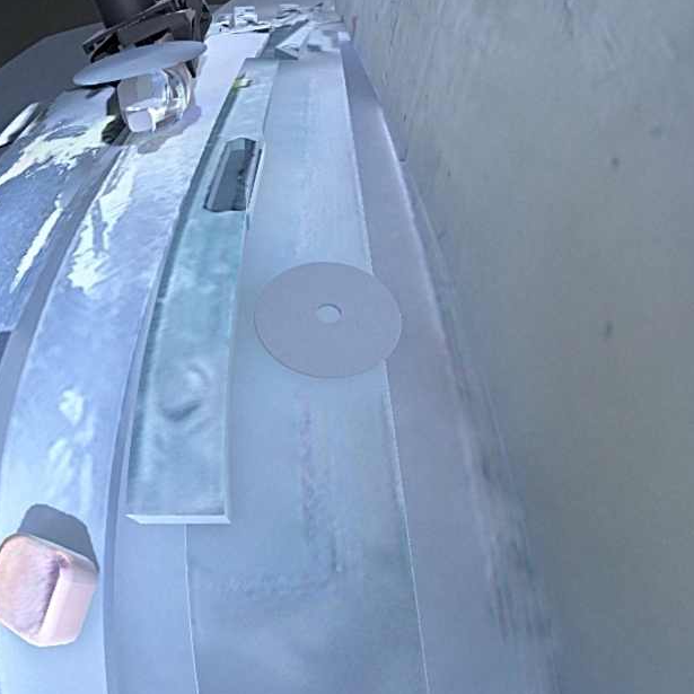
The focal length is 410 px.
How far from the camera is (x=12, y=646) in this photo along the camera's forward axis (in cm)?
12.7

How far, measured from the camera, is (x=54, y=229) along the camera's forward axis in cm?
29.5

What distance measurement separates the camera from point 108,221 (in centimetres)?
30.3

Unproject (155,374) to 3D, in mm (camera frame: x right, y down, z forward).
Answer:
(-104, 13, 207)

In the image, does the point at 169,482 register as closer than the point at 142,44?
Yes

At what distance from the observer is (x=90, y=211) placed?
0.309 metres

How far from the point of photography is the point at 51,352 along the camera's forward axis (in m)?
0.229

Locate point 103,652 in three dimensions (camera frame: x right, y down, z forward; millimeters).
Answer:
(-126, 145, 139)

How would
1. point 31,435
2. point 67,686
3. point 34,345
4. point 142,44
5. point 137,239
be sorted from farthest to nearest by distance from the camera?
1. point 142,44
2. point 137,239
3. point 34,345
4. point 31,435
5. point 67,686

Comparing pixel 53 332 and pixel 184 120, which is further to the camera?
pixel 184 120

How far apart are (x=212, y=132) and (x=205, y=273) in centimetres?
20.2

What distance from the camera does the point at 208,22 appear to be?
1.416 feet

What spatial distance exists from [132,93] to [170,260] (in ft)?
0.563

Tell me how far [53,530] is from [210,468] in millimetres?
105

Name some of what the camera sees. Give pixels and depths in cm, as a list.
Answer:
- flat grey disc [296,314]: 26.2 cm
- pale blue slab [38,168]: 34.9 cm
- pinkish-orange rounded block [53,600]: 12.4 cm
- pale teal bar [190,385]: 20.6 cm

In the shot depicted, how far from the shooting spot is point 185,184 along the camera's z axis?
13.26 inches

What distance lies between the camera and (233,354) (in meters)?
0.235

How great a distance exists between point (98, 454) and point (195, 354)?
0.264 ft
